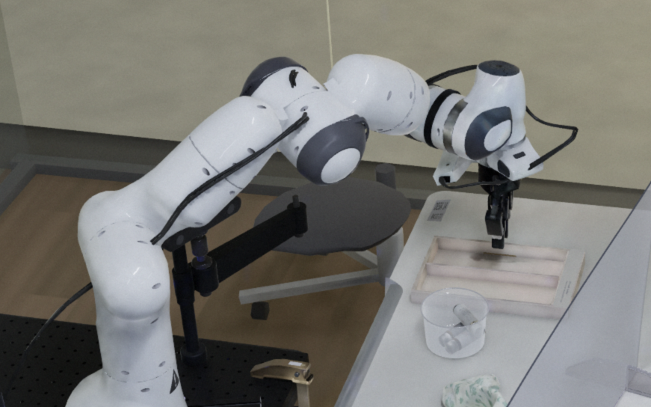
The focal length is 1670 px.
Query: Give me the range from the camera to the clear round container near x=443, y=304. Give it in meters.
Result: 2.89 m.
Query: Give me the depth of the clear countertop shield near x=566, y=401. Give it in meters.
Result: 2.39 m.
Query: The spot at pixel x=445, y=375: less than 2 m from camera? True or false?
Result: False.
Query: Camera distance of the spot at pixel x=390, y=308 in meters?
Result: 2.97 m.
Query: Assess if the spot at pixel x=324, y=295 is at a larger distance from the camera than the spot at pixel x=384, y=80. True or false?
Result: True.
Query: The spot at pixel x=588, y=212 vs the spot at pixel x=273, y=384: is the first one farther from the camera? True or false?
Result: True.
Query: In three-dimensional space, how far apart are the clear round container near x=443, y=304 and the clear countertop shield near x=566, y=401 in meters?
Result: 0.53 m.
